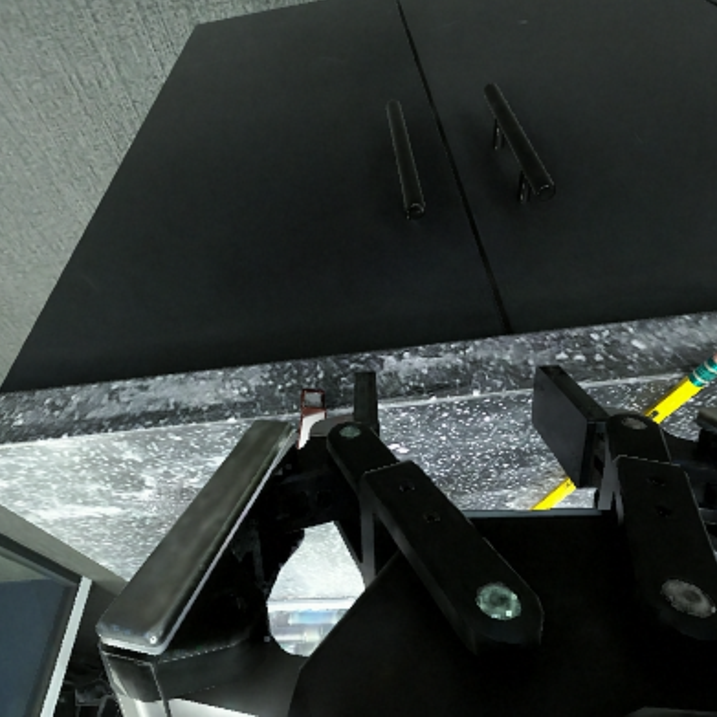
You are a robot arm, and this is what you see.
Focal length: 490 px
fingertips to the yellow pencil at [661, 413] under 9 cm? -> no
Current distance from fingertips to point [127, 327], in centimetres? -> 24 cm
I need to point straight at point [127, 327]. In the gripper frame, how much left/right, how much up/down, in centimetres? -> left: 18 cm / down: 3 cm
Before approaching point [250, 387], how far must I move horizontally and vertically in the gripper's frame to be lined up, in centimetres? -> left: 9 cm / down: 4 cm
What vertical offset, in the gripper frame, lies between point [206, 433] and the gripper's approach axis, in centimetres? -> down: 6 cm
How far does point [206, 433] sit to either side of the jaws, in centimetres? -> left: 11 cm
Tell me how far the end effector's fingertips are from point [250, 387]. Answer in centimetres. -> 12 cm
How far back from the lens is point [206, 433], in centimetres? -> 25 cm
